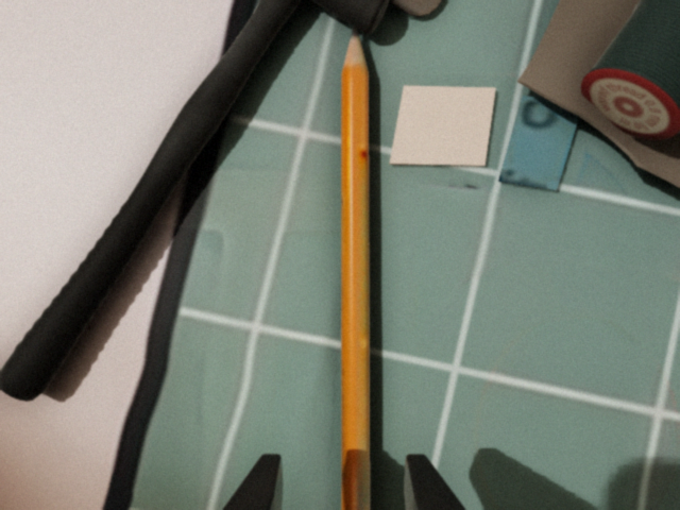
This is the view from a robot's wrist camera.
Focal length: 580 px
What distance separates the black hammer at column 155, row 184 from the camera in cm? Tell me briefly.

Approximately 15.3 centimetres.

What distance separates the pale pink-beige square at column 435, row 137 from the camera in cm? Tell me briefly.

Approximately 16.3 centimetres.

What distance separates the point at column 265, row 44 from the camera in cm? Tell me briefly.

Approximately 15.8 centimetres.

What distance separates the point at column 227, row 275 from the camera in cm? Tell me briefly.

Approximately 16.2 centimetres.

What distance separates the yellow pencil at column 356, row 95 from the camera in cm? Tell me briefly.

Approximately 15.7 centimetres.

